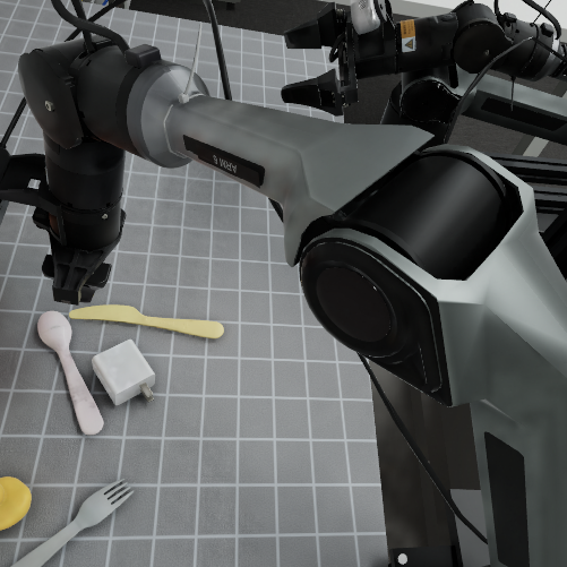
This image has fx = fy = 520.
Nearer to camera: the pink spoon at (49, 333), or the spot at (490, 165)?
spot at (490, 165)
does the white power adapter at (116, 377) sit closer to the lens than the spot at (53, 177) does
No
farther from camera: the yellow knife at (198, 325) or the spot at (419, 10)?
spot at (419, 10)
